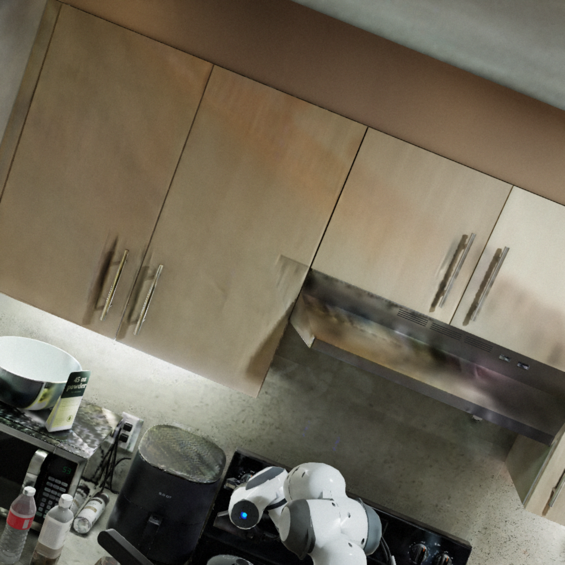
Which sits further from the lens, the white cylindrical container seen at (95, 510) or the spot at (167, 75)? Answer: the white cylindrical container seen at (95, 510)
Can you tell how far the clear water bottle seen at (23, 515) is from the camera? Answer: 202 centimetres
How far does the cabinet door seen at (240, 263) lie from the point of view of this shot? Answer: 208 centimetres
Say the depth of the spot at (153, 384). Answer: 249 centimetres
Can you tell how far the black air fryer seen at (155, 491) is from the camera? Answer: 224 centimetres
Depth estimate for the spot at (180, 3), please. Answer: 198 centimetres
